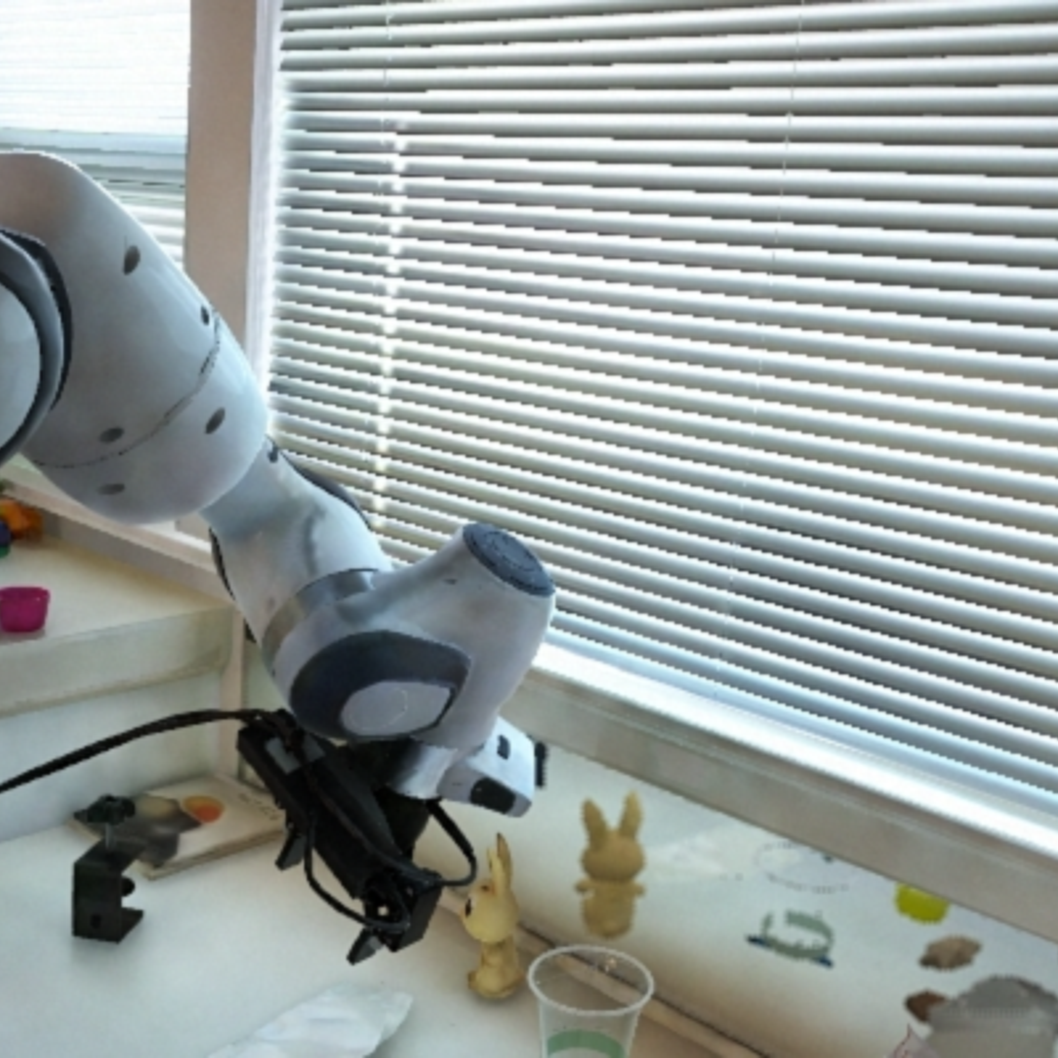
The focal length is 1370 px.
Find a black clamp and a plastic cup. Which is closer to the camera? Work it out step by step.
Black clamp: pixel (96, 919), depth ≈ 125.7 cm
Plastic cup: pixel (572, 990), depth ≈ 106.7 cm
Compare the depths: 106.7 < 125.7
Closer: plastic cup
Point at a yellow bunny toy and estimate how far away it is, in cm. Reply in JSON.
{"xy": [493, 911], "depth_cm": 116.4}
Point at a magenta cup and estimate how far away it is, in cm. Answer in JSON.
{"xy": [17, 604], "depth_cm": 136.8}
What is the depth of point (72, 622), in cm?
143.1
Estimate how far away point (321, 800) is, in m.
0.849
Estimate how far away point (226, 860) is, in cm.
140.4
